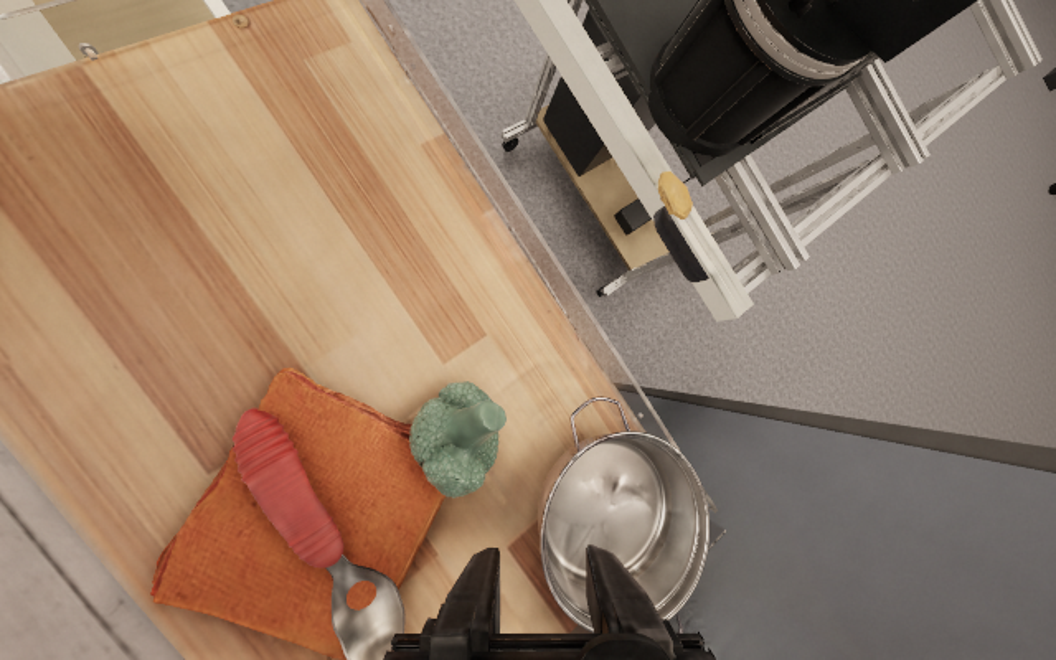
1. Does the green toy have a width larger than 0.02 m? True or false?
True
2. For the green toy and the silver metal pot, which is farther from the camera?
The silver metal pot
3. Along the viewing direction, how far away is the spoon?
0.151 m
